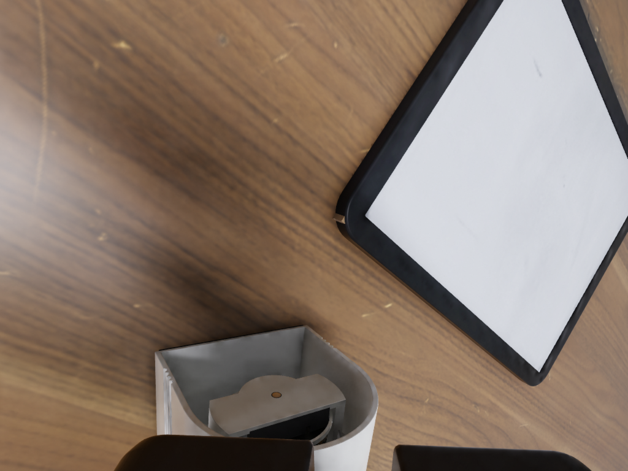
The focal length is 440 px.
Camera distance of the whiteboard @ [458, 170] in centimetres? Tell me briefly. 26.0 centimeters or so.
Of point [229, 329] and point [71, 197], which has the smaller depth? Tell me briefly. It's point [71, 197].
Length of the straight line joining point [398, 113] and the whiteboard @ [458, 170] in centimetres? Tell me briefly. Close to 5.6 centimeters.
